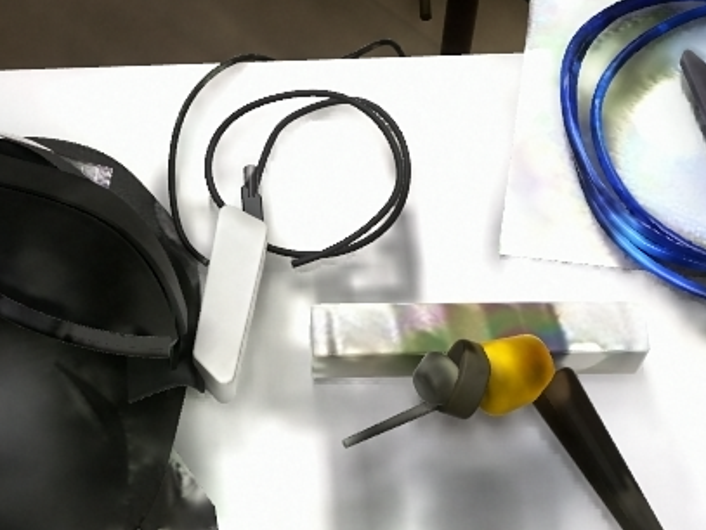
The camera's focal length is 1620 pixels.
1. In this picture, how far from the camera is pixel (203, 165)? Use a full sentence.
The distance between the camera and pixel (203, 165) comes out to 33.7 in.
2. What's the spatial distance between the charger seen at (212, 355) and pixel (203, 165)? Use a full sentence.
The distance of the charger seen at (212, 355) from pixel (203, 165) is about 5.0 in.
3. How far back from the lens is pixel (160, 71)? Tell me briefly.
The distance from the camera to pixel (160, 71) is 34.7 in.
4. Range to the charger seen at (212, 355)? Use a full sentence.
The camera is separated from the charger seen at (212, 355) by 30.5 in.
